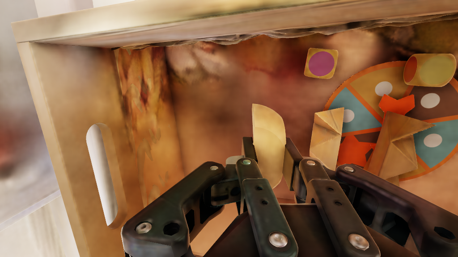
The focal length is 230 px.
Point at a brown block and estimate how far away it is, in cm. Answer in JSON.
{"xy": [400, 150], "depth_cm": 15.2}
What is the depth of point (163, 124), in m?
0.213
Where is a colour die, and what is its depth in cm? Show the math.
Position in the image: (315, 59)
Opposite edges: (306, 60), (336, 65)
Size in the image = √((336 - 306)² + (65 - 60)²) = 30 px
Actual size ≈ 2.0 cm
Distance = focal length × actual size / size in the image = 230 × 2.0 / 30 = 15.3 cm
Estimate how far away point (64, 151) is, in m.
0.124
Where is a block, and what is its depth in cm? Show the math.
Position in the image: (326, 153)
Opposite edges: (311, 135), (340, 139)
Size in the image = √((340 - 311)² + (139 - 135)²) = 29 px
Actual size ≈ 2.3 cm
Distance = focal length × actual size / size in the image = 230 × 2.3 / 29 = 18.2 cm
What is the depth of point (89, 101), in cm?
13.8
